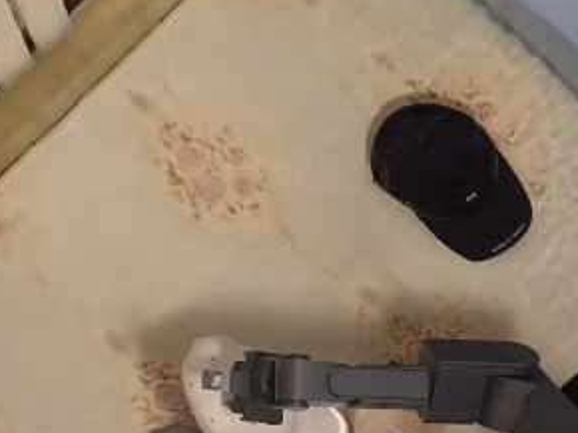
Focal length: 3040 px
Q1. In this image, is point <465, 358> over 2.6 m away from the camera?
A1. Yep

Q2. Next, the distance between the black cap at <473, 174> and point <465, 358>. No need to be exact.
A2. About 0.4 m.

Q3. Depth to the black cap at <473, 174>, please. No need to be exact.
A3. About 4.7 m from the camera.

